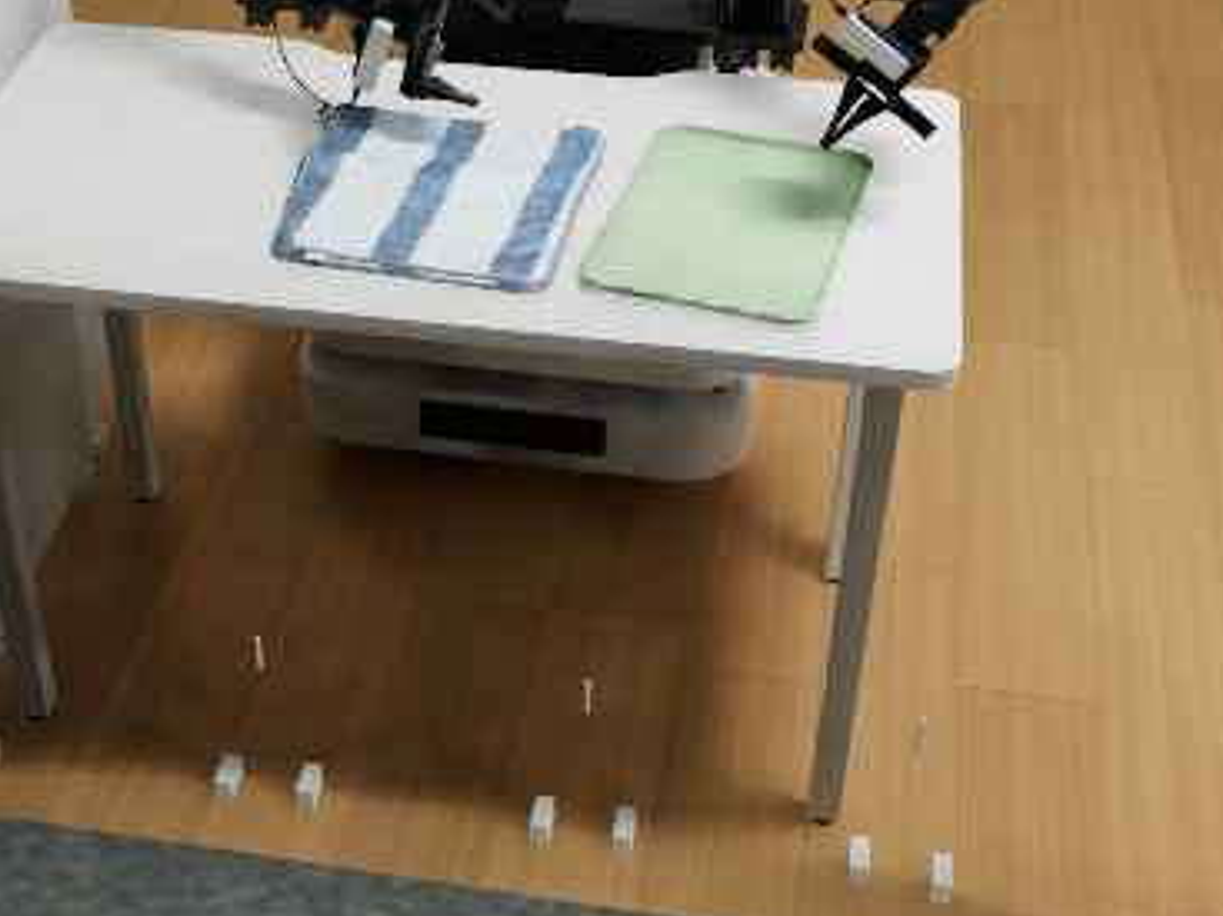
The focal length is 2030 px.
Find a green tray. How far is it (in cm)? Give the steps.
Location: (738, 231)
Edges: (616, 199), (846, 242)
Apparent size = √((846 - 616)² + (242 - 199)²) = 234 px
Physical size ≈ 26.5 cm
Depth = focal length · physical size / apparent size = 2030 · 26.5 / 234 = 229.9 cm
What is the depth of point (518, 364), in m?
2.963
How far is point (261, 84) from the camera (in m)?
2.574
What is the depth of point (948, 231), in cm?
228.8
